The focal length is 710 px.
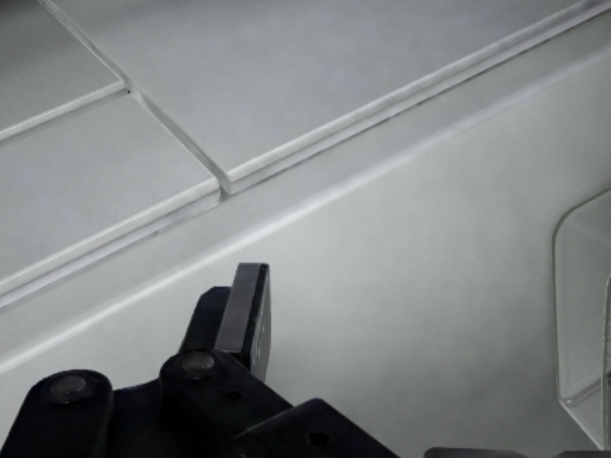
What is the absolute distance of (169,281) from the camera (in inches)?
11.11

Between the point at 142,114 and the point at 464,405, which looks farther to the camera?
the point at 142,114

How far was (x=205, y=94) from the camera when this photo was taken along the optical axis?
1.425 feet

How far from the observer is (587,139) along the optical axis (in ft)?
1.17

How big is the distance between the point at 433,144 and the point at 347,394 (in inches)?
5.18

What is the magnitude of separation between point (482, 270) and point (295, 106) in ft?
0.44

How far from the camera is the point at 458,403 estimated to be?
399 millimetres

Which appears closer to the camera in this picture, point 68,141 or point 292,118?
point 292,118

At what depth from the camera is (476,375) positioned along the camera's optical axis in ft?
1.30

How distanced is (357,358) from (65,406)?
25.2 centimetres

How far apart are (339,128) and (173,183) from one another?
87mm

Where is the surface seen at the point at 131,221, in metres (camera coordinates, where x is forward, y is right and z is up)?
(0.334, -0.080, 0.004)

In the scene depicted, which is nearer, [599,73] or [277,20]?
[599,73]

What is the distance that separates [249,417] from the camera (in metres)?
0.10

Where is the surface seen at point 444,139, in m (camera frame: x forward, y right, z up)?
(0.315, 0.062, 0.040)

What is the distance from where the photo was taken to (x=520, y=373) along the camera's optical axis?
0.41m

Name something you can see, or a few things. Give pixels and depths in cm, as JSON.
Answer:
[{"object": "cabinet drawer", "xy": [108, 188], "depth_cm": 36.5}]

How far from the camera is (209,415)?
10.1 cm
